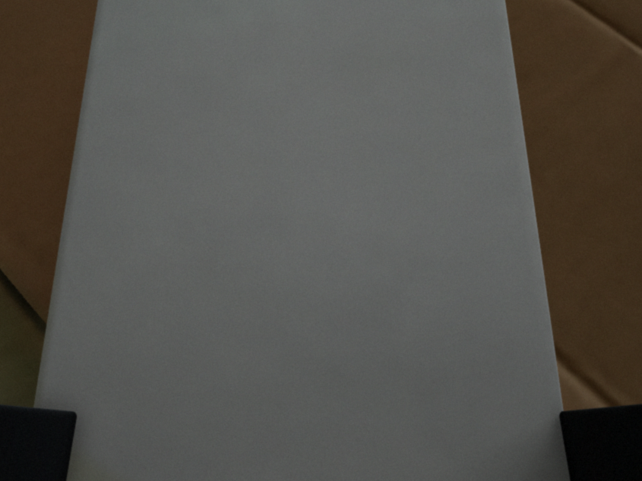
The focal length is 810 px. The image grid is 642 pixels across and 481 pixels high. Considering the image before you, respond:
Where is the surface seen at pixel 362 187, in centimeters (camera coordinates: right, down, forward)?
(0.4, -0.5, 7.9)

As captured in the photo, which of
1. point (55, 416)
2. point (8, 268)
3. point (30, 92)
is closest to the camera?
point (55, 416)

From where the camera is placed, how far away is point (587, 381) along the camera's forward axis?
18.8 centimetres

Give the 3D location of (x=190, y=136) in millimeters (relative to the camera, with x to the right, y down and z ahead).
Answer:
(-13, -11, 81)

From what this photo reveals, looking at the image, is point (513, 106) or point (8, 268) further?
point (8, 268)

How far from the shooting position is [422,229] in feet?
0.254

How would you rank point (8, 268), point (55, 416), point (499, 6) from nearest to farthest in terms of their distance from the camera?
1. point (55, 416)
2. point (499, 6)
3. point (8, 268)

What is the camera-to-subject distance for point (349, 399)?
70 mm

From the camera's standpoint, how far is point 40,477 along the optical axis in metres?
0.061

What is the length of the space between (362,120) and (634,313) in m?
0.137

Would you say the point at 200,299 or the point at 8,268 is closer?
the point at 200,299

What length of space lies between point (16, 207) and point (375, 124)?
15.2cm

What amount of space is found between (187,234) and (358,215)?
0.016 metres

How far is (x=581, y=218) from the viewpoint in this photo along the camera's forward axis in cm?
20.8

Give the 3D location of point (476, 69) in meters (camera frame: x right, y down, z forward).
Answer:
(0.017, -0.018, 0.086)

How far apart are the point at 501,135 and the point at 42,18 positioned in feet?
0.640

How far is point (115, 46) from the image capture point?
8.6 cm

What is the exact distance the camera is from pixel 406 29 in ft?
0.289

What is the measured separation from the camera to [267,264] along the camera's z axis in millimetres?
75

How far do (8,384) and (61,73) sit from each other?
3.55 inches

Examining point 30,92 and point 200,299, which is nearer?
point 200,299

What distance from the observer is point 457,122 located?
0.083 meters
